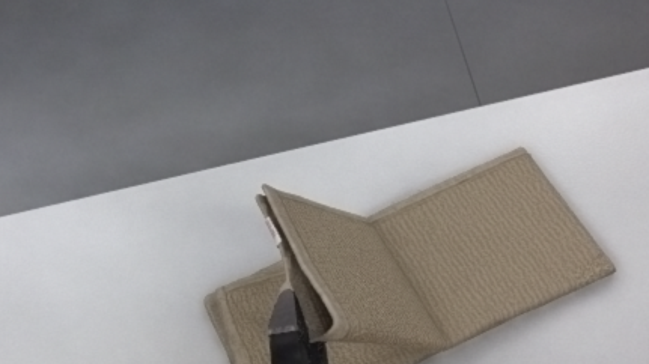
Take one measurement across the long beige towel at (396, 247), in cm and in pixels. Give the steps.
Real size ≈ 39.5 cm
Opposite edges: (216, 333), (546, 177)
Size in the image = √((546 - 216)² + (333 - 177)²) = 365 px
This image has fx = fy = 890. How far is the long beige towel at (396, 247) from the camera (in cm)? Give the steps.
Depth = focal length · real size / size in the image = 890 · 39.5 / 365 = 96.3 cm
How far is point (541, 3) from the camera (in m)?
2.03
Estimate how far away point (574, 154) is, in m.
0.99
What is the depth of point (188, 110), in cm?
208.4
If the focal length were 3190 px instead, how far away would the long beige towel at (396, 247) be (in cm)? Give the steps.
Depth = focal length · real size / size in the image = 3190 · 39.5 / 365 = 345.2 cm
